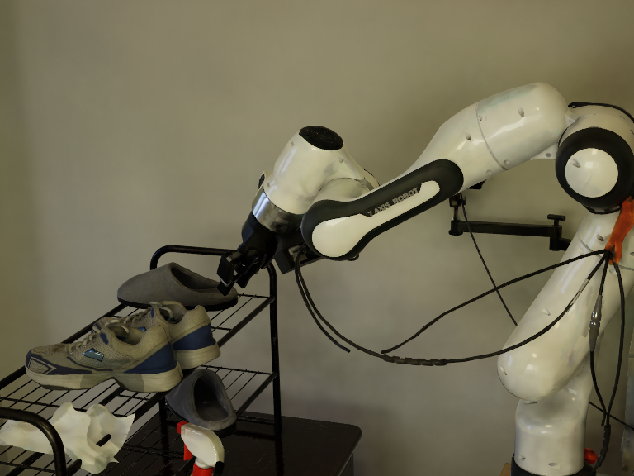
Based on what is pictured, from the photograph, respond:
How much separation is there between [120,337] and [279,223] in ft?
1.139

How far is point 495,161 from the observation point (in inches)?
55.43

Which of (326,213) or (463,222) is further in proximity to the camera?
(463,222)

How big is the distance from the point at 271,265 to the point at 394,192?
704 mm

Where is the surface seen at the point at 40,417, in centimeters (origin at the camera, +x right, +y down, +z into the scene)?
(-38.5, 25.0, 136.4)

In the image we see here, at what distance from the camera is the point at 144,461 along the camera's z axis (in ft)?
6.783

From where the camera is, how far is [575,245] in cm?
143.5

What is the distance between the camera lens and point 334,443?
2122 mm

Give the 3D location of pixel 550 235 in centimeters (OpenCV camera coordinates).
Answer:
(49.5, -0.6, 207.9)

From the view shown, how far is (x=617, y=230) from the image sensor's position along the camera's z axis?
4.410 ft

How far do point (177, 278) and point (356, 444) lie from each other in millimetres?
528

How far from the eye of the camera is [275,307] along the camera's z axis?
6.892 ft

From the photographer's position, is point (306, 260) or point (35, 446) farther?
point (306, 260)

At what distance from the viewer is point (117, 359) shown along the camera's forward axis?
63.90 inches

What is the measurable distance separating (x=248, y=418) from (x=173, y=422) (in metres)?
0.178

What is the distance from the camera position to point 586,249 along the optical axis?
1.414 metres

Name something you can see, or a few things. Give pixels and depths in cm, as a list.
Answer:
- grey blue sneaker (144, 352): 161.8 cm
- black metal shoe rack (276, 383): 214.7 cm
- white tissue (94, 425): 150.0 cm

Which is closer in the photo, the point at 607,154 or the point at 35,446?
the point at 607,154
